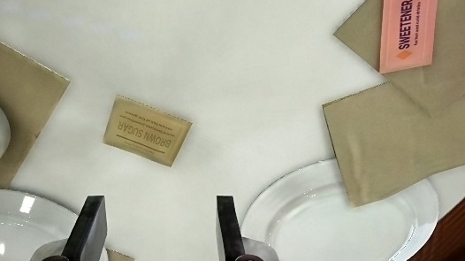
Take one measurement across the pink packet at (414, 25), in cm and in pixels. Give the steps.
Real span ≈ 3.6 cm
Edge pixels: (381, 24), (434, 27)
Span in pixels = √((434 − 381)² + (27 − 24)²) = 53 px
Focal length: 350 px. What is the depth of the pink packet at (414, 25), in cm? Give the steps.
Distance = focal length × real span / span in pixels = 350 × 3.6 / 53 = 23.8 cm
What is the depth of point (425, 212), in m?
0.327
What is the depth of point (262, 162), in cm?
30.4
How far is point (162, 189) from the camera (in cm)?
32.1
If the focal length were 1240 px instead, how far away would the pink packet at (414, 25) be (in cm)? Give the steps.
Distance = focal length × real span / span in pixels = 1240 × 3.6 / 53 = 84.2 cm
